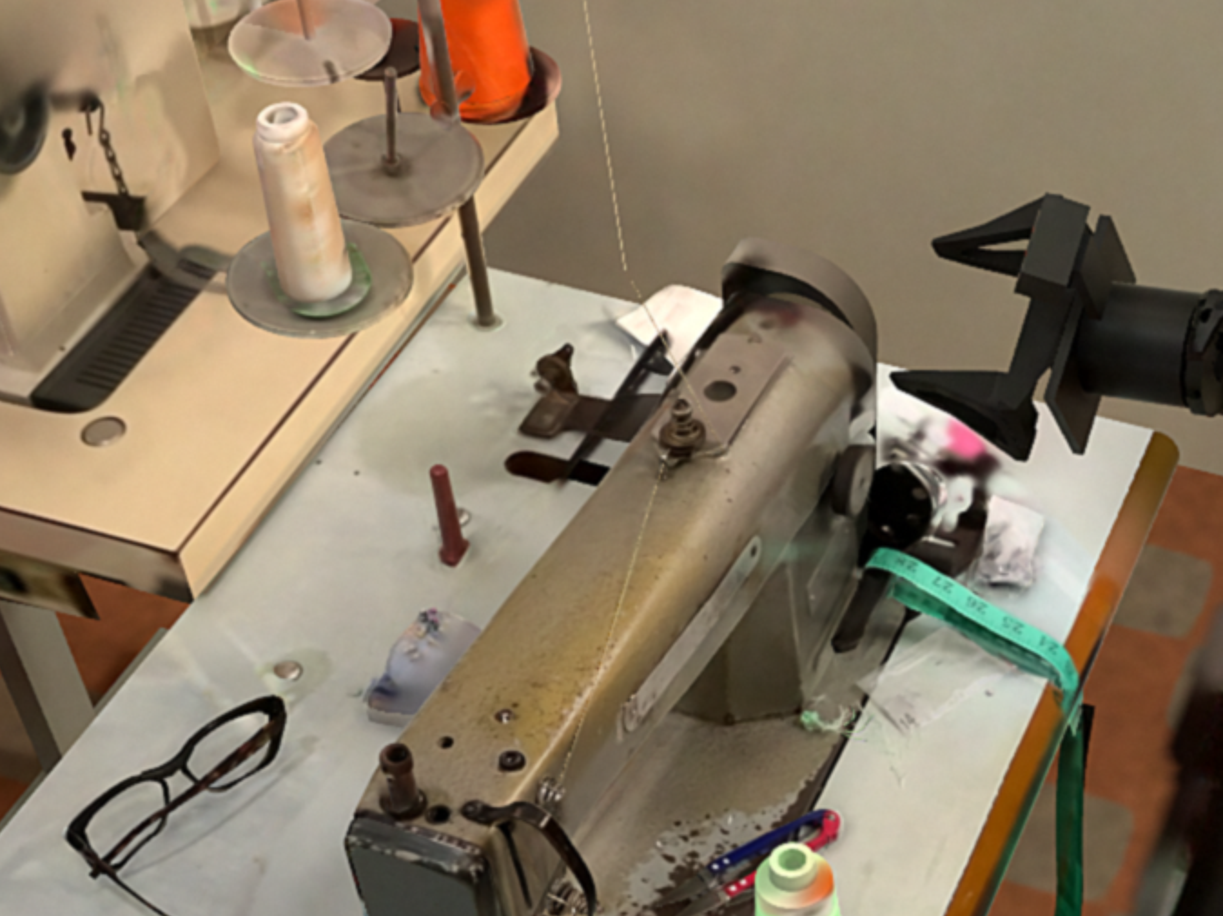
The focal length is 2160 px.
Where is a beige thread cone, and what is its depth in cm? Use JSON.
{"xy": [287, 129], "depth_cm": 119.9}
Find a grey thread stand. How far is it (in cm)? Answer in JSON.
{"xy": [380, 173], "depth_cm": 136.2}
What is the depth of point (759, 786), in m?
1.267
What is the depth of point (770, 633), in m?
1.246
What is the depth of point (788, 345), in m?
1.187
